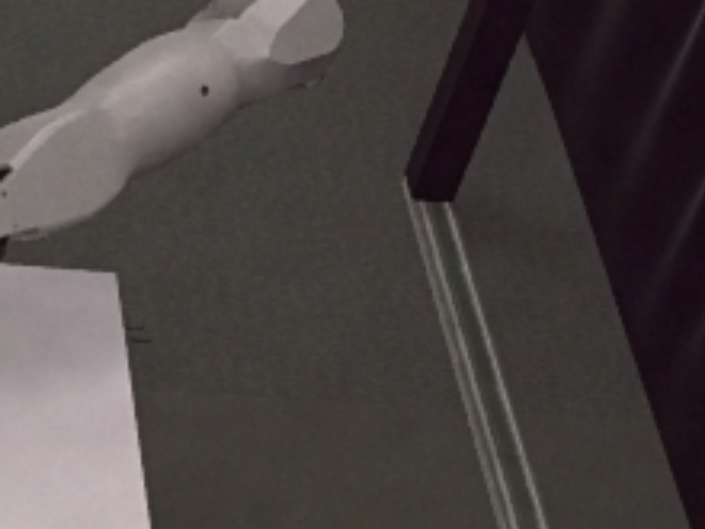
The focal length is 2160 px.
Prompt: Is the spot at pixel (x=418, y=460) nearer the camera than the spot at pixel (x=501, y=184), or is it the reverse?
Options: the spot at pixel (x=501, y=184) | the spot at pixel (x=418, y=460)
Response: the spot at pixel (x=418, y=460)

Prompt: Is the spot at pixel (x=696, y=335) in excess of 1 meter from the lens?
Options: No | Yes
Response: Yes

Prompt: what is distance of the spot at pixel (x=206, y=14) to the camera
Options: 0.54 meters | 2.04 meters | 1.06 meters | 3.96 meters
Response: 2.04 meters

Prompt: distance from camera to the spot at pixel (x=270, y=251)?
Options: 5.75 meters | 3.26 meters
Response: 3.26 meters

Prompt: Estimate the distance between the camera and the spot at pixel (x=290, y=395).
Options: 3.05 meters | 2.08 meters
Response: 3.05 meters

